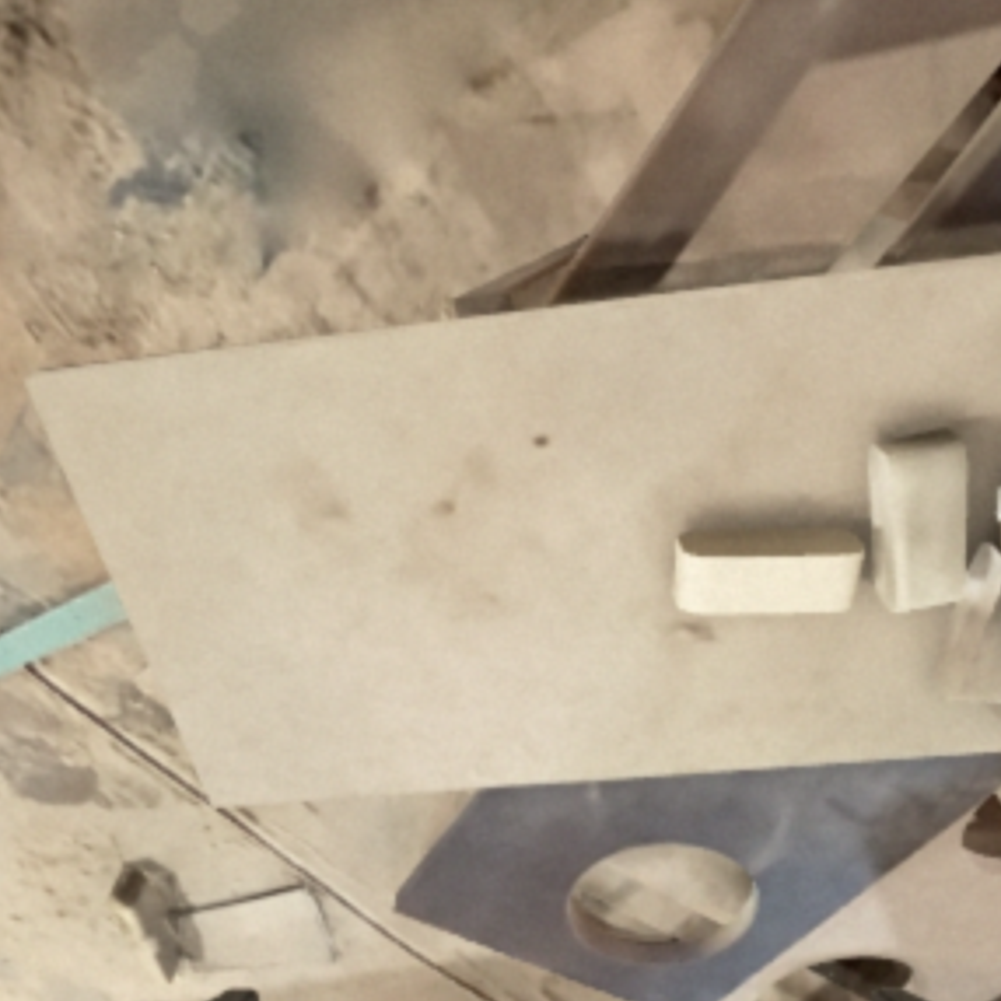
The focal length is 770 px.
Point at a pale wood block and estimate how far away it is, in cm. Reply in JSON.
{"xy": [708, 568], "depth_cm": 26.5}
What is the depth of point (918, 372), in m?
0.250
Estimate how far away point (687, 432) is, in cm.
26.2
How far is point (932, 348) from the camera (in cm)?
24.6
